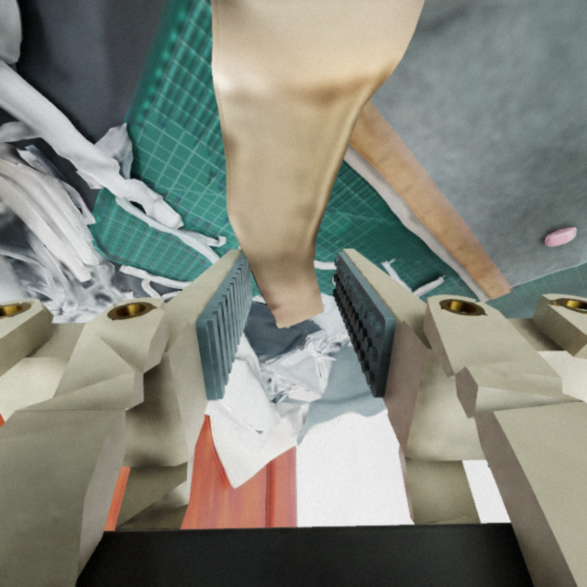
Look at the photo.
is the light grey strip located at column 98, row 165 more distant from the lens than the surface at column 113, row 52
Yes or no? yes
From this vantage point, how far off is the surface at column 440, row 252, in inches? 10.6 in
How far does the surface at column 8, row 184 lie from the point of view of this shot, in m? 0.189 m
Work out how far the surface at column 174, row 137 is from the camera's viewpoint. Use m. 0.176 m
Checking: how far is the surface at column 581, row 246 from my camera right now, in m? 0.271 m
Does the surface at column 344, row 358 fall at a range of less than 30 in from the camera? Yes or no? yes
